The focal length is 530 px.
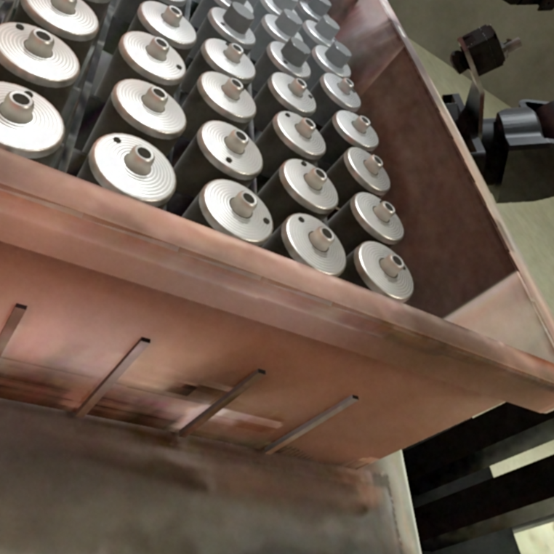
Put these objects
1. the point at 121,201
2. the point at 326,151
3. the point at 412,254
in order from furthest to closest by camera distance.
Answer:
the point at 326,151 > the point at 412,254 > the point at 121,201

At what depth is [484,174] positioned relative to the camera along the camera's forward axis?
442 mm

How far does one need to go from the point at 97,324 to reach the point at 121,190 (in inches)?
1.90

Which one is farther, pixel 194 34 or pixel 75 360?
pixel 194 34

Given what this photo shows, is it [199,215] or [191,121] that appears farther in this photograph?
[191,121]

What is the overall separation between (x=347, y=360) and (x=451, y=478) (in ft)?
2.987

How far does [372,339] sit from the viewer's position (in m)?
0.166

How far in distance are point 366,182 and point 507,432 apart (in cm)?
70.0

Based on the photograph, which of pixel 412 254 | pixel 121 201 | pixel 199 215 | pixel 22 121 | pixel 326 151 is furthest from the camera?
pixel 326 151

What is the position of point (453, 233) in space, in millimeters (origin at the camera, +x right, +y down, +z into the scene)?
(92, -23, 285)

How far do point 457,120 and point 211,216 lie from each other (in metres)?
0.312

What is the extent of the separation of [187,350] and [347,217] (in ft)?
0.429

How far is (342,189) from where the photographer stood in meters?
0.307

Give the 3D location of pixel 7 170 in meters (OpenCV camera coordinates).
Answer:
(-0.057, -0.023, 0.109)

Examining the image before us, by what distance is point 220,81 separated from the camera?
0.267 metres

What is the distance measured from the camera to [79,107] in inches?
8.57

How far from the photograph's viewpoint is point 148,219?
126 mm

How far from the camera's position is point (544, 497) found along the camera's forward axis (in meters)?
0.792

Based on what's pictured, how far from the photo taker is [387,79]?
38.4 cm

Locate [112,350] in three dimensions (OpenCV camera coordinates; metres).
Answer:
(-0.055, 0.025, 0.179)

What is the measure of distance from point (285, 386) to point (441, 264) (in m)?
0.123

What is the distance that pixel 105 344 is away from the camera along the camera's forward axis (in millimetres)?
175

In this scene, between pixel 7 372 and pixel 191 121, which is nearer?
pixel 7 372
